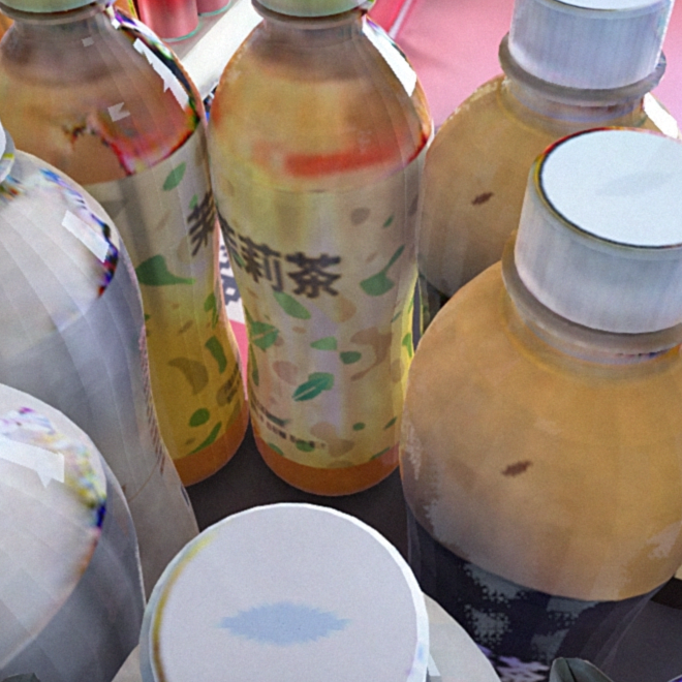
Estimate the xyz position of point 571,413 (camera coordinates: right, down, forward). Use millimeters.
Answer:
(40, 13, 152)

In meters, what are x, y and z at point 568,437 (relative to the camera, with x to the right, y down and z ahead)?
(0.039, 0.017, 0.152)

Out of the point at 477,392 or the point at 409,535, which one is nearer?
the point at 477,392

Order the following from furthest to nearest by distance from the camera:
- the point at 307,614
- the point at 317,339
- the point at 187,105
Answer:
1. the point at 317,339
2. the point at 187,105
3. the point at 307,614

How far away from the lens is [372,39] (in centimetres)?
22.3

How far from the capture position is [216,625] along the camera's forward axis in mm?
92

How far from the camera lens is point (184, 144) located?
0.241m

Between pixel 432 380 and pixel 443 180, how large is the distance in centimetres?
6.5

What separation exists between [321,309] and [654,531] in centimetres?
12.7

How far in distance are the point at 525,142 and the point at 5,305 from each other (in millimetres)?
119

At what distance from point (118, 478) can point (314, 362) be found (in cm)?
7.7

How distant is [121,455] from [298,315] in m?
0.068

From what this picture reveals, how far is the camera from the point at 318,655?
0.294ft

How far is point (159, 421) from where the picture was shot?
31.0 cm

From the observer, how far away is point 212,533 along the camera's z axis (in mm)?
99

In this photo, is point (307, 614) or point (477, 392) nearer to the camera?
point (307, 614)

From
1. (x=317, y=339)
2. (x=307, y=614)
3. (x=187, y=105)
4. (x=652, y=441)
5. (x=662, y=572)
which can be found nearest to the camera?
(x=307, y=614)

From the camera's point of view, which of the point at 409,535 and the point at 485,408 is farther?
the point at 409,535

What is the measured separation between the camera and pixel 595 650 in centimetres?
20.8

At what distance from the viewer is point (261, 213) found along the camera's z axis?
0.236m

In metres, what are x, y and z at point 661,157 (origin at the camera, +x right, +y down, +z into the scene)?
(0.053, -0.030, 0.145)

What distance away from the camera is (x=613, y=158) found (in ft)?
0.476

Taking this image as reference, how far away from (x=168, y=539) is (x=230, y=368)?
0.246 ft
